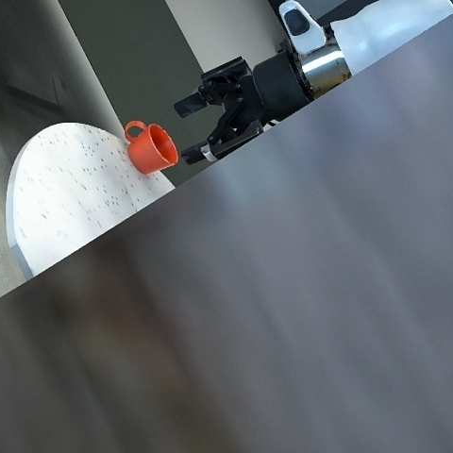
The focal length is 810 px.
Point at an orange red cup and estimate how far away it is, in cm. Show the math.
Location: (142, 148)
Edge pixels: (140, 121), (159, 170)
Apparent span = sqrt((159 - 140)**2 + (170 - 121)**2) = 53 px
True span ~ 6.5 cm
Depth = focal length * true span / apparent span = 810 * 6.5 / 53 = 99.3 cm
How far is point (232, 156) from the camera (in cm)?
63.6
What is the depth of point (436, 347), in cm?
58.2
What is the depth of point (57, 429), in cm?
73.2
